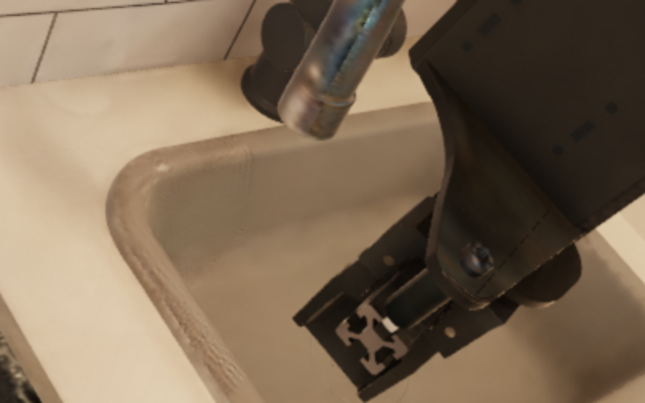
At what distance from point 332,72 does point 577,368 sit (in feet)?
0.929

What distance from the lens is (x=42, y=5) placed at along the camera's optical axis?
1.268 feet

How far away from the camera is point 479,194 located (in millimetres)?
178

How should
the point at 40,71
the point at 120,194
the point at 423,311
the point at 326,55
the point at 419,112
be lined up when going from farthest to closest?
the point at 419,112
the point at 40,71
the point at 120,194
the point at 326,55
the point at 423,311

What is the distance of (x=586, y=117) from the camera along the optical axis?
0.590ft

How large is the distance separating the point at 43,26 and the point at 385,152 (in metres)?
0.182

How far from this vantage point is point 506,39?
0.596 feet

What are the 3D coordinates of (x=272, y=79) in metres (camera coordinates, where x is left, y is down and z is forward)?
(0.022, -0.053, 0.461)

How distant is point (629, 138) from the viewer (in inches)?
6.98

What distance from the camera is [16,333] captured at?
0.330 meters

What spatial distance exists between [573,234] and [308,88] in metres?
0.129

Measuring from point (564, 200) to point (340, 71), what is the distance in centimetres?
12.0

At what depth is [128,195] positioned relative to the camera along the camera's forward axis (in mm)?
390

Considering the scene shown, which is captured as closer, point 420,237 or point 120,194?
point 420,237

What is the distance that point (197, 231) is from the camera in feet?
1.482

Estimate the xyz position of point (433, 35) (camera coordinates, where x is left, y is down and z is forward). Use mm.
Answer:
(-20, -30, 190)

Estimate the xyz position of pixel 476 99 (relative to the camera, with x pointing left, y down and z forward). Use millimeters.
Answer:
(-28, -18, 190)

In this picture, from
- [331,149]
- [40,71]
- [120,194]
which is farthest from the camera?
[331,149]

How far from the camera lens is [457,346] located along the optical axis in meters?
0.192

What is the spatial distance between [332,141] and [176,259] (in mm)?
87

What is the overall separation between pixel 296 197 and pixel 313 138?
0.177 metres

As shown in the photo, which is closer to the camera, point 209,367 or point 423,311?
point 423,311

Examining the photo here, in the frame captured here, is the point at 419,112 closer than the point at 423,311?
No
